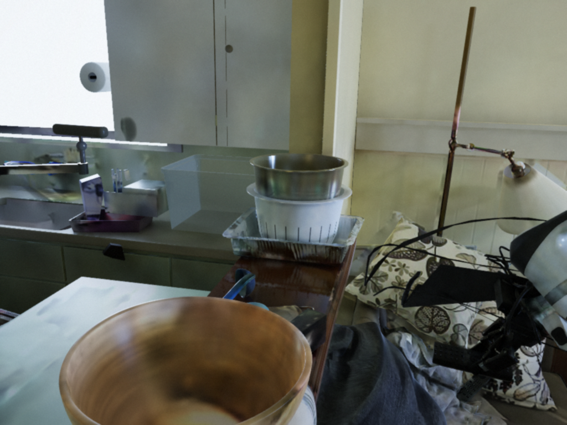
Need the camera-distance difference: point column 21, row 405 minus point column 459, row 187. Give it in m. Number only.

-1.13

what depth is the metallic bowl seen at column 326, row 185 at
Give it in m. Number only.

1.11

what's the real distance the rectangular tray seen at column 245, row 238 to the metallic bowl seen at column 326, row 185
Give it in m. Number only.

0.23

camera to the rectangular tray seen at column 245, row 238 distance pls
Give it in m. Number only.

1.14

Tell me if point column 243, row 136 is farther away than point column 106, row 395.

yes

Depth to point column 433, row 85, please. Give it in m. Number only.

1.94

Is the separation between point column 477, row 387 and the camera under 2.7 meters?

yes

